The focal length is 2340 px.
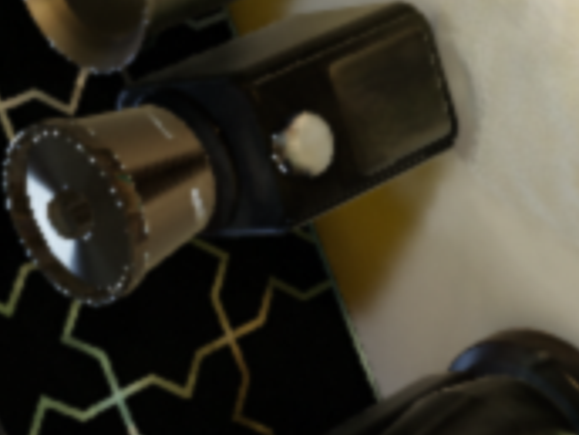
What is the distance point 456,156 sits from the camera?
64.13 inches

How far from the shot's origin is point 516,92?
61.45 inches

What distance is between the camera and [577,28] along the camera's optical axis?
1.50m

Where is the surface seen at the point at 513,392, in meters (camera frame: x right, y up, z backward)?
(0.151, -0.119, -1.579)

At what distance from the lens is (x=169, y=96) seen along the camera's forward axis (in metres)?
1.54

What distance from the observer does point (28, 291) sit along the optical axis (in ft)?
5.26

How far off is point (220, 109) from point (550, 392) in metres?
0.30

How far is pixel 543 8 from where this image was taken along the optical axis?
1514mm

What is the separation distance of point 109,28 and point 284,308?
26.4 centimetres

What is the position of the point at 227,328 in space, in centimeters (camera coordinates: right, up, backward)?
(-4.5, -8.0, -170.0)

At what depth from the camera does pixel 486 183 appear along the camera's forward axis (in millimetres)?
1612

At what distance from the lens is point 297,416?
5.668 ft

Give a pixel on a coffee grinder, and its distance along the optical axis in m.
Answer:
(297, 143), 1.490 m

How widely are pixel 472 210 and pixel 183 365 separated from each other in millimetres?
233
